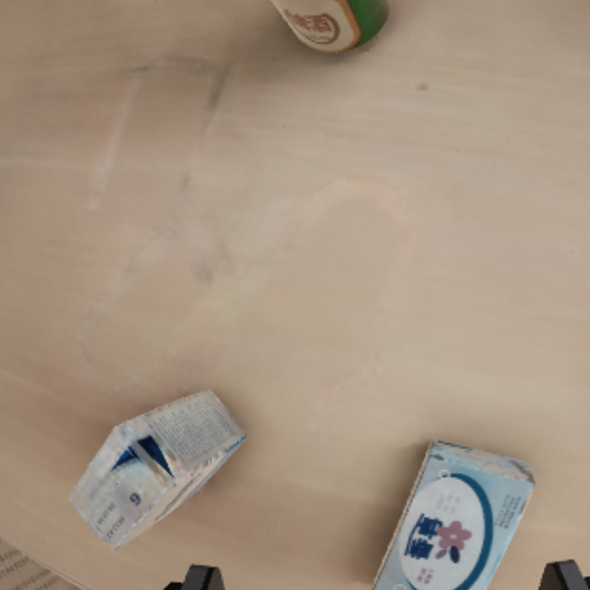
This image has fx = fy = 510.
**Compare point (92, 132) and the light blue soap box at (459, 480): which is nearer the fingertips?**
light blue soap box at (459, 480)

**how far do the fingers have to go forward to get to point (295, 256)
In mm, please. Just the number.**
201

**Please say distance from gripper finger tip until point (197, 262). In mm, please. Just the number.**
245

**To point my fingers straight at point (295, 256), up or down in my image?**
up

**From the jaws, how far left or right is point (295, 256) (mm)?**
47 left

